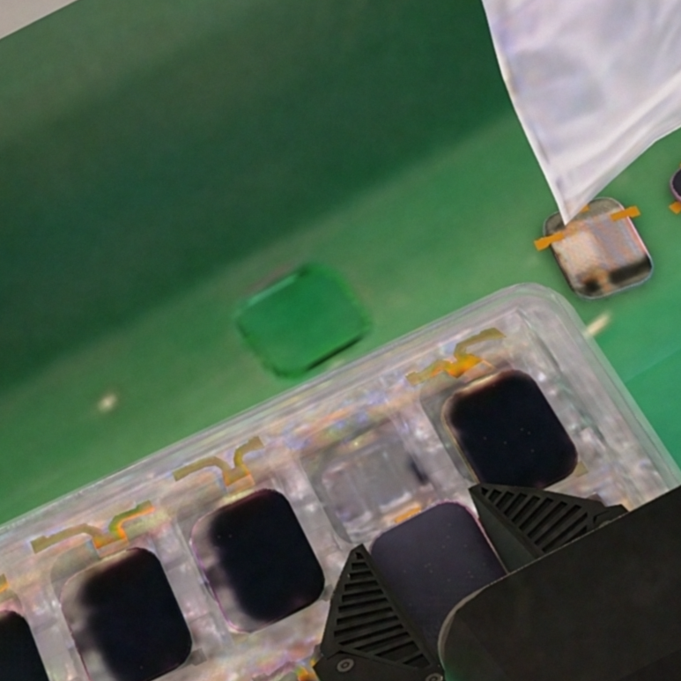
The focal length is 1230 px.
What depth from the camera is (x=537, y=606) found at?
0.469 feet

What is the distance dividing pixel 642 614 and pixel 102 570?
30.8cm

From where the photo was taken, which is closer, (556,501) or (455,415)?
(556,501)

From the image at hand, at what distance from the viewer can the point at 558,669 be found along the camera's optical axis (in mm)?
132

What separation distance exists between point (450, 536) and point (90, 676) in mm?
129

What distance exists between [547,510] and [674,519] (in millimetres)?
202

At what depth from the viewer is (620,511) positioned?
0.336m

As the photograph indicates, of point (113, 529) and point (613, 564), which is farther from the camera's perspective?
point (113, 529)

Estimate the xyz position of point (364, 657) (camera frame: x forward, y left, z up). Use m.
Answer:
(0.321, -0.006, -0.083)

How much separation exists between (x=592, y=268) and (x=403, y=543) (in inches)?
7.46

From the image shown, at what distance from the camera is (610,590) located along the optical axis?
0.462 ft

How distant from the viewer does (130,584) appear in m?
0.414

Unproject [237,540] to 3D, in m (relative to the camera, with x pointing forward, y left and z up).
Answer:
(0.418, 0.035, -0.068)

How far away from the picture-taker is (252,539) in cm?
41.8

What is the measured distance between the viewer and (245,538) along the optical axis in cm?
41.8

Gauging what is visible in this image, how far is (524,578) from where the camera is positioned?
149 millimetres

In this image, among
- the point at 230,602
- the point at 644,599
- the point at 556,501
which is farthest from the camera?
the point at 230,602
